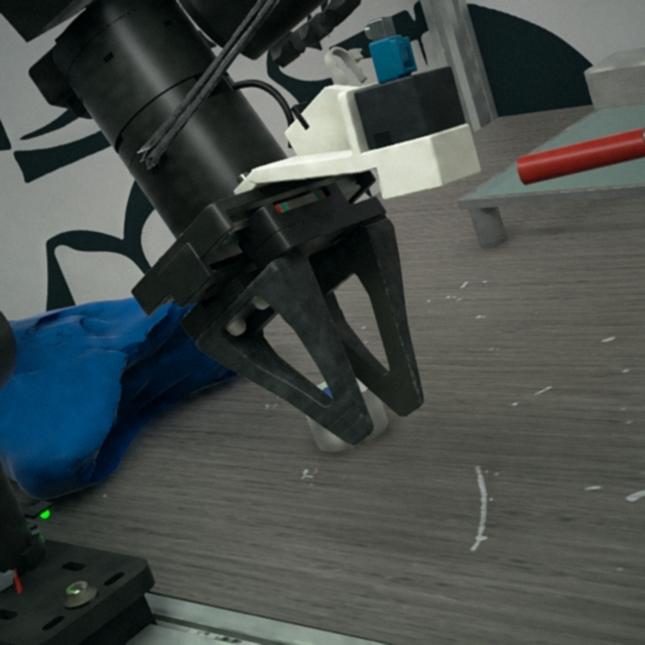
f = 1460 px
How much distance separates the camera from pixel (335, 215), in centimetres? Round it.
57
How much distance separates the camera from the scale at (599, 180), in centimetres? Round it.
93
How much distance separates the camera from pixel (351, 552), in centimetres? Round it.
66
